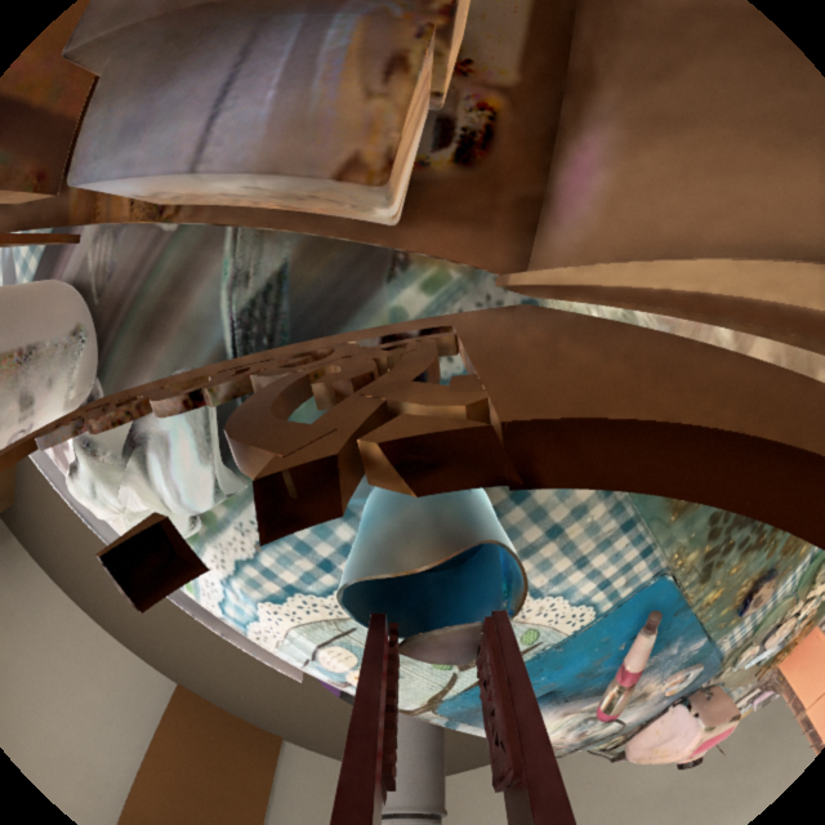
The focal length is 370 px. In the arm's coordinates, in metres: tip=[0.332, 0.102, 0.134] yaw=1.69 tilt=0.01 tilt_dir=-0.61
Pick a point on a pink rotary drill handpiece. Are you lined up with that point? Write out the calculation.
Pink rotary drill handpiece: pixel (645, 645)
Going straight down, the gripper lands at: (430, 521)
Offset right in the image: about 0.151 m
Offset up in the image: about -0.120 m
Image right, in the arm's axes = (cos(yaw), sin(yaw)) = (cos(1.69), sin(1.69)) = (-0.119, 0.993)
Image up, in the arm's axes = (-sin(yaw), cos(yaw)) = (-0.993, -0.119)
Move = offset right * image right + offset up * image up = 0.151 * (-0.119, 0.993) + (-0.120) * (-0.993, -0.119) = (0.101, 0.164) m
Target = tip + move = (0.332, 0.102) + (0.101, 0.164) = (0.433, 0.266) m
Length of the move = sqrt(0.101^2 + 0.164^2) = 0.193 m
Lined up (within 0.02 m)? 0.193 >= 0.02, so no
